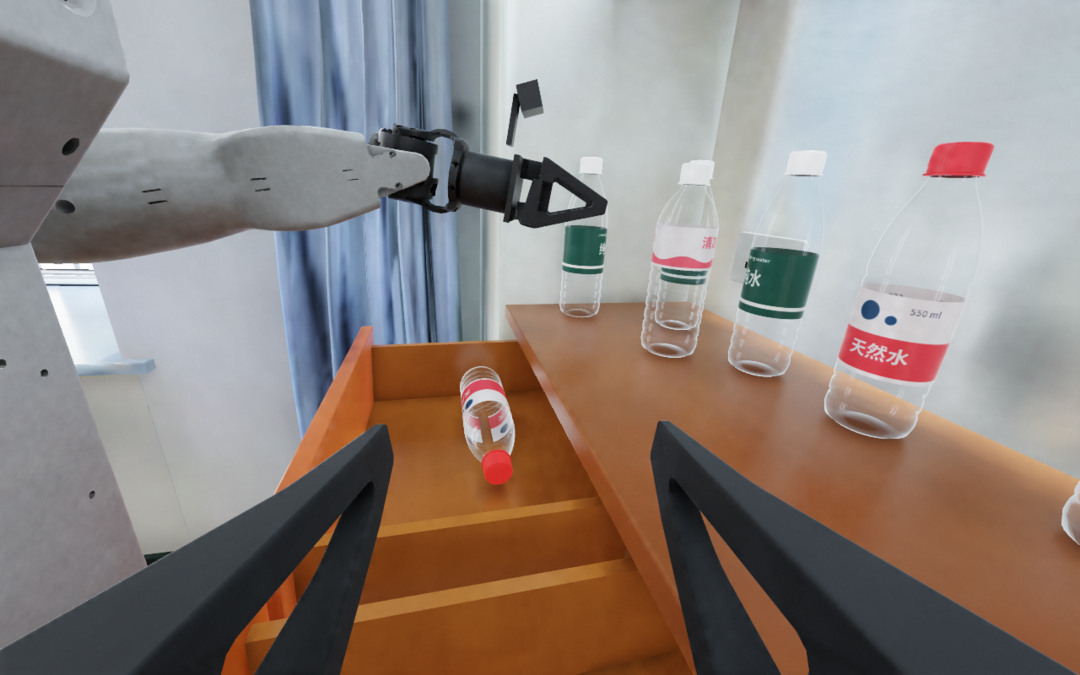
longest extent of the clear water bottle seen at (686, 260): 19 cm.
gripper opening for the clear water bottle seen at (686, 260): 6 cm.
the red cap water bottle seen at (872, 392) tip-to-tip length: 20 cm.
